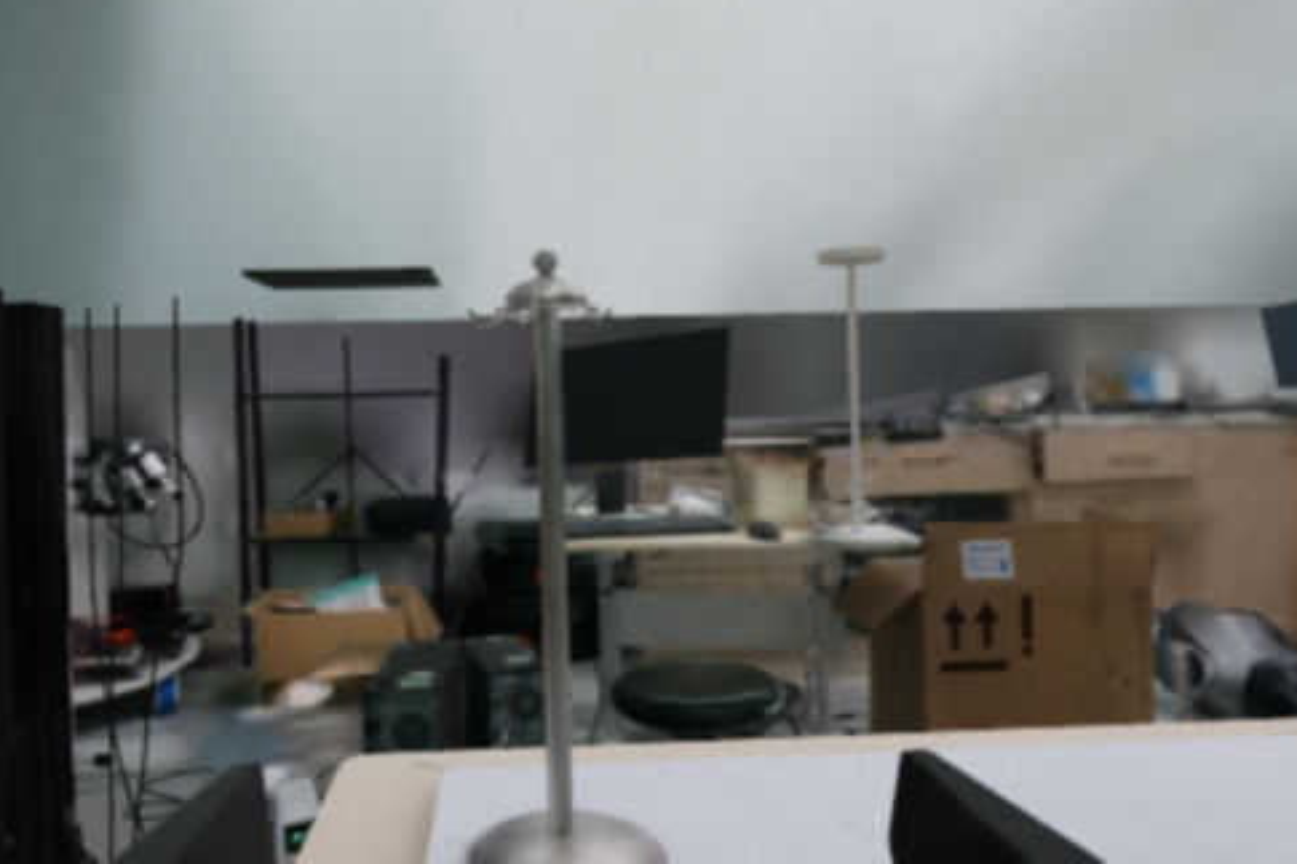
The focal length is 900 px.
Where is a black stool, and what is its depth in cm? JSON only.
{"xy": [701, 710], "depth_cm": 153.1}
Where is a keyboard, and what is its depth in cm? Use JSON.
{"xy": [637, 528], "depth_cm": 205.4}
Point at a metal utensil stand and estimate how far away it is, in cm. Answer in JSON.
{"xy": [514, 838], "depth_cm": 63.8}
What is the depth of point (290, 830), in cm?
175.8
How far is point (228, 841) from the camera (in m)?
0.088
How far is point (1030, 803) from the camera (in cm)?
71.4
